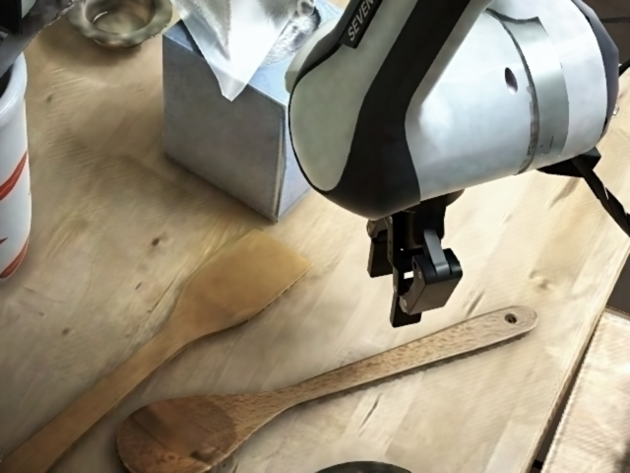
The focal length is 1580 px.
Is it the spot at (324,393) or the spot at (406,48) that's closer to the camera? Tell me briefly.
I'd say the spot at (406,48).
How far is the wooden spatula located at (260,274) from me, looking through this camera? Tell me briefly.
About 118 centimeters from the camera.
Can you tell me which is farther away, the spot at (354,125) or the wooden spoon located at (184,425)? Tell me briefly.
Probably the wooden spoon located at (184,425).
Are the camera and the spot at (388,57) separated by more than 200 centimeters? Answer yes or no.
No.
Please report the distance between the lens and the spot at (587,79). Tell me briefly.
84 centimeters or so.
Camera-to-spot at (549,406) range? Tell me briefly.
113 centimeters or so.
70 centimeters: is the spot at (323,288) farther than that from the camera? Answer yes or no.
Yes.
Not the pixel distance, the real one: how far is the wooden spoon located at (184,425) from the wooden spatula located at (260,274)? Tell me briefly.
15 centimeters or so.
